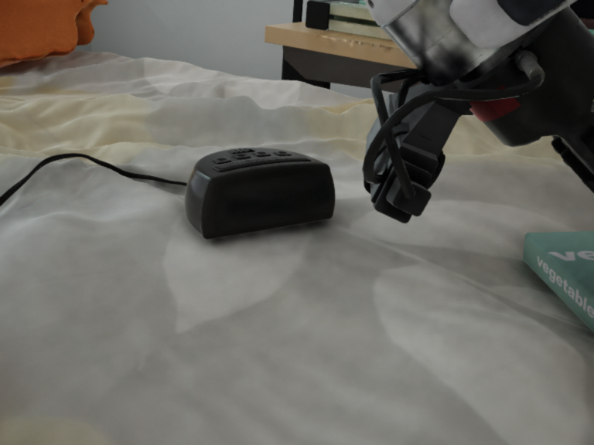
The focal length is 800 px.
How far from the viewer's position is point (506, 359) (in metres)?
0.390

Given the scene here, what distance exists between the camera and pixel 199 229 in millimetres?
515

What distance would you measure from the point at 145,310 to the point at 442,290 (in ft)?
0.572

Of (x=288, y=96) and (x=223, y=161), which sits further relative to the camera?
(x=288, y=96)

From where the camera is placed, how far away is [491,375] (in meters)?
0.383

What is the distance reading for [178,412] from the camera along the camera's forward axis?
14.23 inches

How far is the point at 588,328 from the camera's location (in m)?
0.464

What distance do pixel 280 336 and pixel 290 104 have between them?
495 millimetres

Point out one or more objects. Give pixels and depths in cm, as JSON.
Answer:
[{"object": "alarm clock", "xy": [305, 194], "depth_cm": 53.9}, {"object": "black cord", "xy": [19, 184], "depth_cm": 56.2}]

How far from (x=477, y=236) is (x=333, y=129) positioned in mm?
238

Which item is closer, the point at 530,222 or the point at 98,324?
the point at 98,324

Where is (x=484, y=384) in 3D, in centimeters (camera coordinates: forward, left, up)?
(37.9, -8.8, -7.6)

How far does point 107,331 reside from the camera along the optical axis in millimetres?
421

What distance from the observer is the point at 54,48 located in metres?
0.963

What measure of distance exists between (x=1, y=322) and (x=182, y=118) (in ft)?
1.226

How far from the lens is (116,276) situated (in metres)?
0.471

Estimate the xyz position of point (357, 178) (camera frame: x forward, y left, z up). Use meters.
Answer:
(0.667, -0.050, 0.036)

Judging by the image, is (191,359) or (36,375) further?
(191,359)
